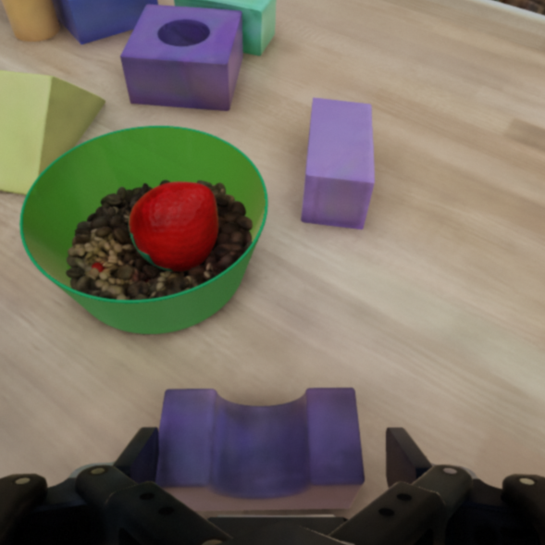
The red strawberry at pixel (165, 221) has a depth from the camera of 245 millimeters.
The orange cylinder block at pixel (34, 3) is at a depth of 407 millimeters.
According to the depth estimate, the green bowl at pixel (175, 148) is 294 millimeters from the camera.
